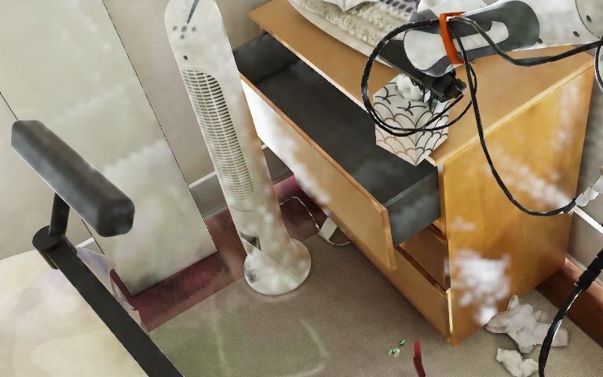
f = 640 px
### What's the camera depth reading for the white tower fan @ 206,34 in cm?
147

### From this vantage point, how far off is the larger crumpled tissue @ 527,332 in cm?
186

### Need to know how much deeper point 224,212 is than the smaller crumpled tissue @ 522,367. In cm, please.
66

